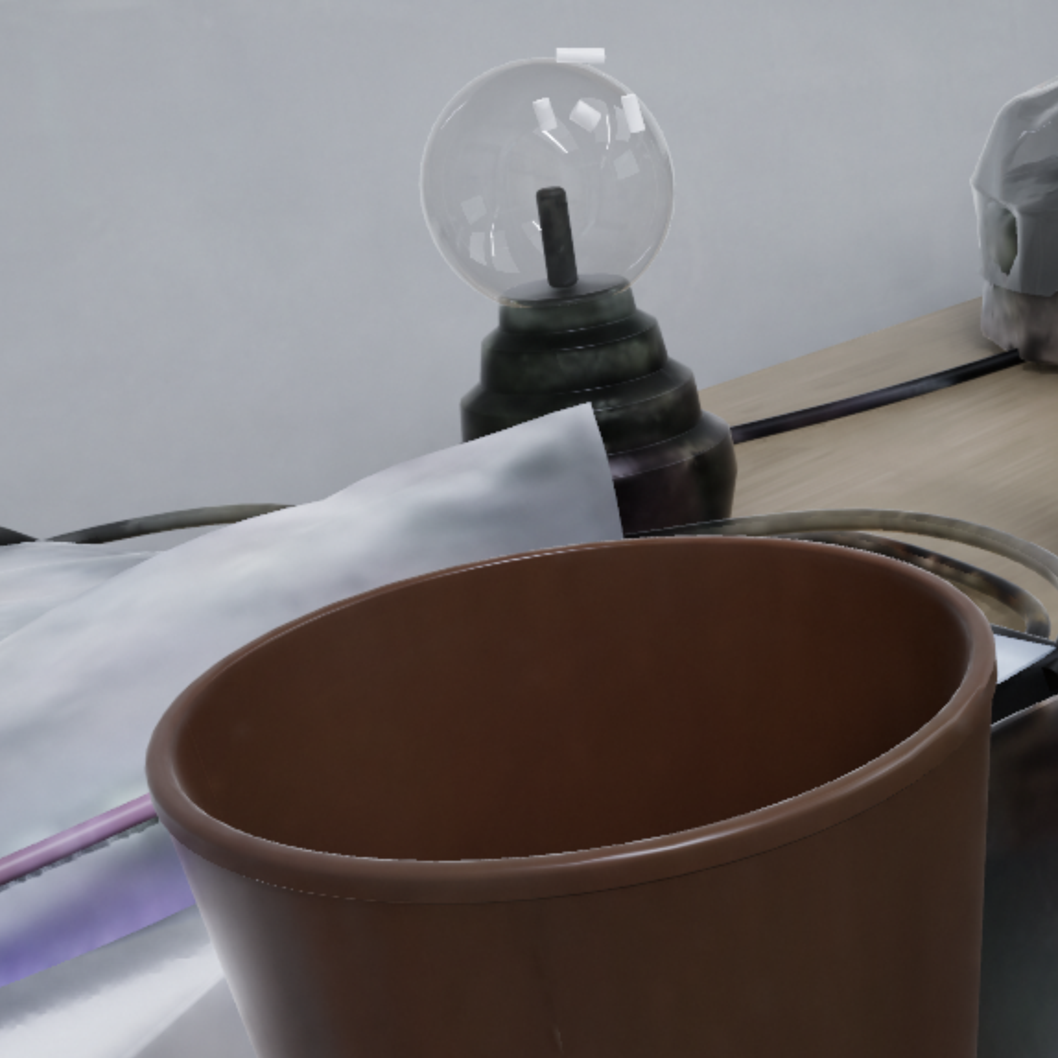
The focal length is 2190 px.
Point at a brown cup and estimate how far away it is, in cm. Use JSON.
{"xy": [695, 793], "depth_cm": 26.9}
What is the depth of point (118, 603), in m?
0.33
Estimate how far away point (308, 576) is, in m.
0.33
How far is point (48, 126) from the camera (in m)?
0.71
